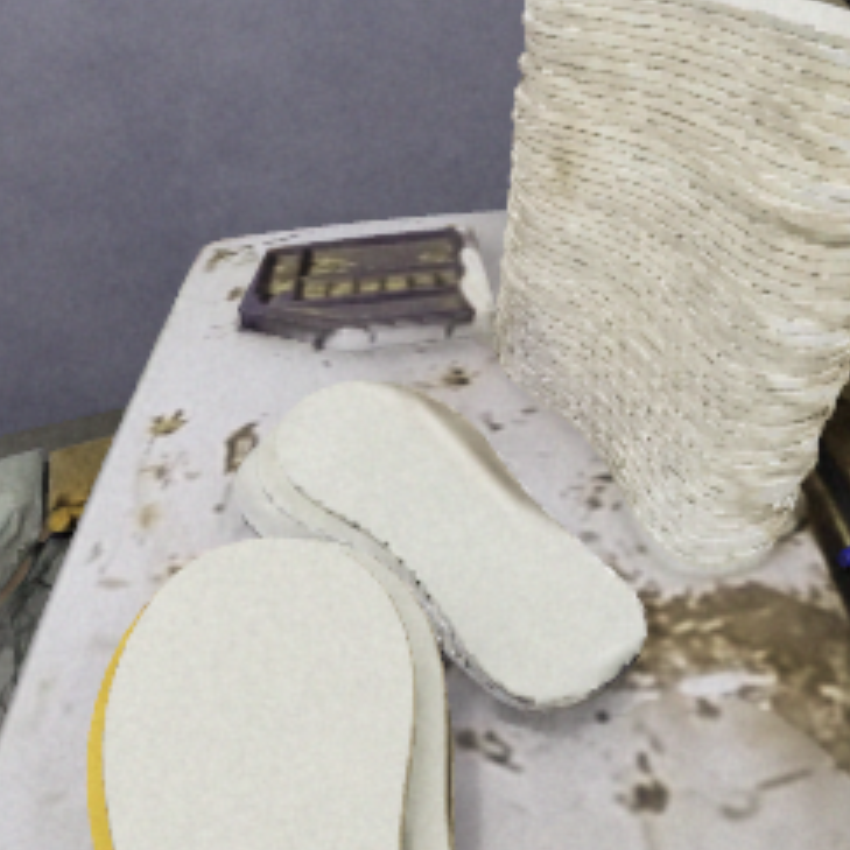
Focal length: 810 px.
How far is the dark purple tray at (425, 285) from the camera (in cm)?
42.3
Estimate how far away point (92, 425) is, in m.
1.67
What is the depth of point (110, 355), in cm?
160.1
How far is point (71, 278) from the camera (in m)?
1.47
